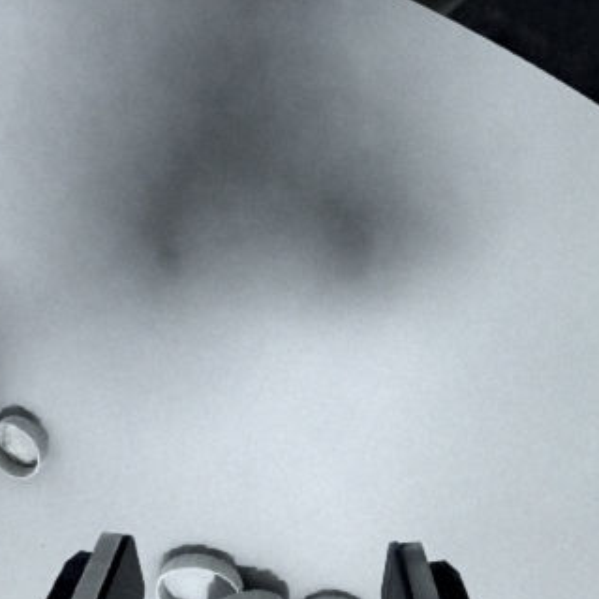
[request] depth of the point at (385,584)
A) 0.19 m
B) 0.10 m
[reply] B
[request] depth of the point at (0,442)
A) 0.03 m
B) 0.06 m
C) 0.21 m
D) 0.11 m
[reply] C
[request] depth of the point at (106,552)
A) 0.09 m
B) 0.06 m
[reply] A
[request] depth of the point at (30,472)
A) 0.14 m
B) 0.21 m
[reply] B
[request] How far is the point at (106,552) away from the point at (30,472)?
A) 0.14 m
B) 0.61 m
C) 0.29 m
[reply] A
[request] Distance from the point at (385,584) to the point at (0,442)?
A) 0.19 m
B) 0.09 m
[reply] A
